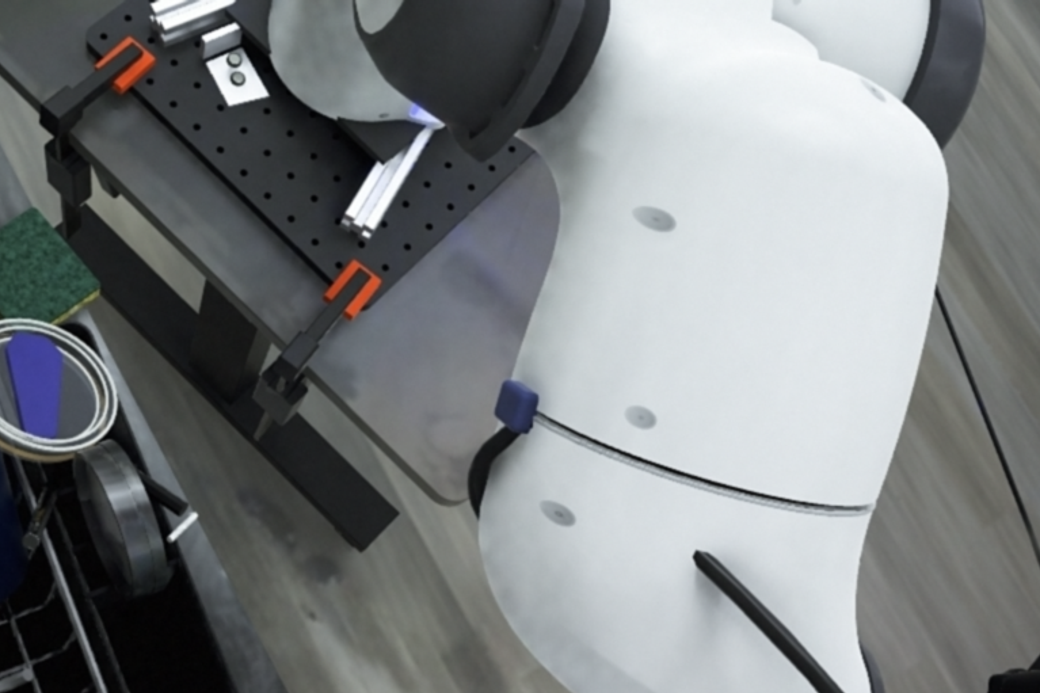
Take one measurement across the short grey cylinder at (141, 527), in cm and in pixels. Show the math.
True size ≈ 8.5 cm
Endpoints: (104, 440), (166, 585)
Size in the image = √((166 − 104)² + (585 − 440)²) = 158 px
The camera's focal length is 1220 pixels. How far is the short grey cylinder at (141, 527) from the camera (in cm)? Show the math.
Depth = focal length × true size ÷ size in the image = 1220 × 8.5 ÷ 158 = 65.6 cm
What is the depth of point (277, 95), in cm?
94.9
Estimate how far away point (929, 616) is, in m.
1.822
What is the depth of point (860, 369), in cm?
30.9
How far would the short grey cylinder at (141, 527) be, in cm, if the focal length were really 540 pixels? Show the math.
Depth = focal length × true size ÷ size in the image = 540 × 8.5 ÷ 158 = 29.1 cm
